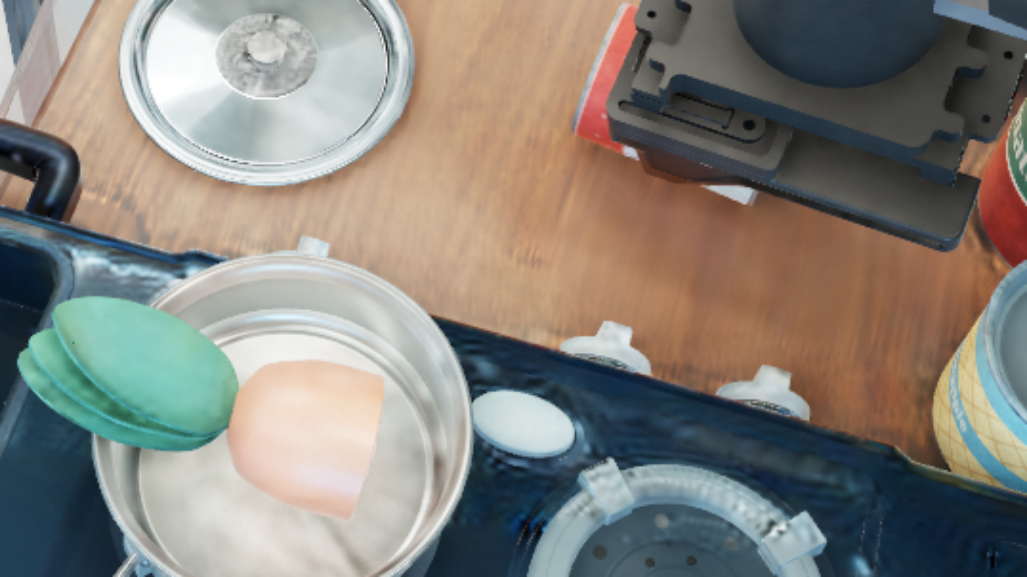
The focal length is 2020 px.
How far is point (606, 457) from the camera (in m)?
0.560
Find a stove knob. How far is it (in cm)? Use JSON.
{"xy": [768, 377], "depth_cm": 58.6}
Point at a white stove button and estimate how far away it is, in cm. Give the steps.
Position in the image: (499, 425)
Edges: (523, 394), (523, 456)
Apparent span = 456 - 394 = 62 px
Actual span ≈ 1.8 cm
Distance from the camera = focal length * actual span / apparent span = 2020 * 1.8 / 62 = 58.6 cm
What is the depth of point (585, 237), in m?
0.644
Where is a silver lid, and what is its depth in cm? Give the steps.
Position in the image: (245, 104)
Edges: (118, 61), (414, 61)
Apparent span = 414 - 118 = 296 px
Actual span ≈ 9.9 cm
Distance from the camera = focal length * actual span / apparent span = 2020 * 9.9 / 296 = 67.6 cm
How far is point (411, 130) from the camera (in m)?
0.664
